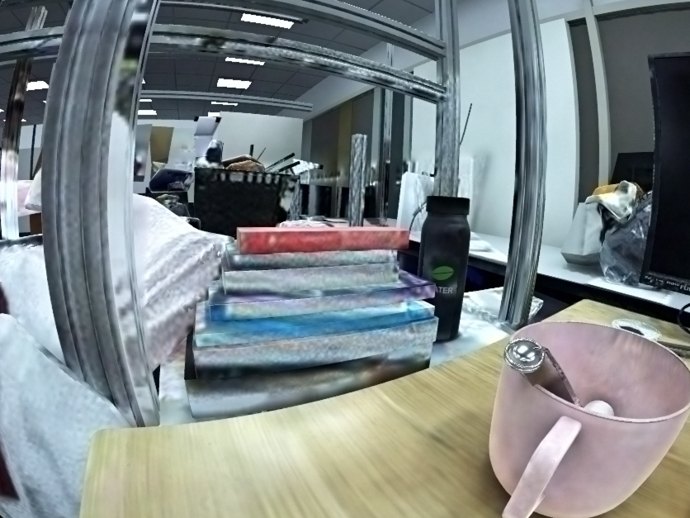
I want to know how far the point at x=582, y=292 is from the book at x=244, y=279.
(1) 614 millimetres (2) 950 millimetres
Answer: 2
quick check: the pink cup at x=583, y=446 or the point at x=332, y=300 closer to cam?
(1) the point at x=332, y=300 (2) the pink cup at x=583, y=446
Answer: 2
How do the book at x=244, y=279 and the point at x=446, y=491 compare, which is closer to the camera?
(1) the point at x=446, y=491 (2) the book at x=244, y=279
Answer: 1
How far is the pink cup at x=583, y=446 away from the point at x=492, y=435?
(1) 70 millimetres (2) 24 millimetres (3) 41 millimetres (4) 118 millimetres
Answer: 1
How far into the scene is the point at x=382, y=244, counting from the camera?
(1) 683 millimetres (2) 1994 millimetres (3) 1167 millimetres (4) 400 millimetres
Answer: 4
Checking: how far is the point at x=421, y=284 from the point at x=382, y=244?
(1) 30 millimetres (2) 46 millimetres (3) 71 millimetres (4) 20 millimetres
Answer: 3
